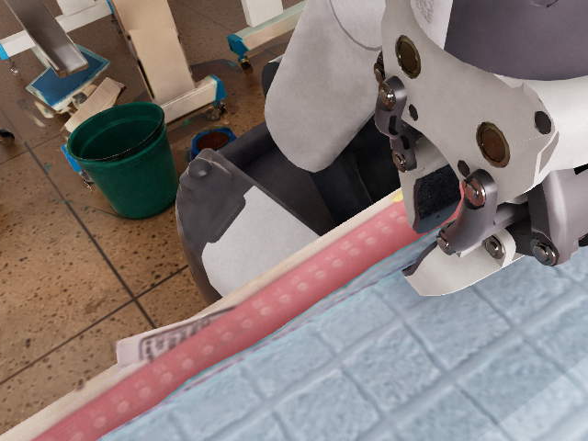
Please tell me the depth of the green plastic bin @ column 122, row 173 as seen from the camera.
around 4.6 feet
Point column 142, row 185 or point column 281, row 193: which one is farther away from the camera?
point column 142, row 185
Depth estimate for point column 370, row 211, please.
around 1.0 feet
